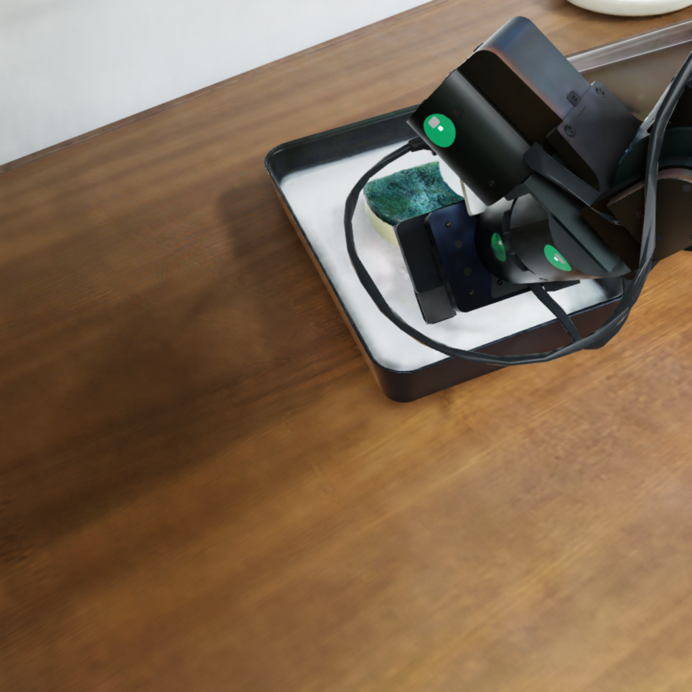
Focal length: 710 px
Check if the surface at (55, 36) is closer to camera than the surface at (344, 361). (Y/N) N
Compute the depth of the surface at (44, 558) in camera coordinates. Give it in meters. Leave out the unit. 0.411
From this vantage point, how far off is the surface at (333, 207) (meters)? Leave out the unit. 0.581
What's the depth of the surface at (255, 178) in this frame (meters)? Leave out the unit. 0.636
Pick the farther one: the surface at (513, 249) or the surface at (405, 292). surface at (405, 292)
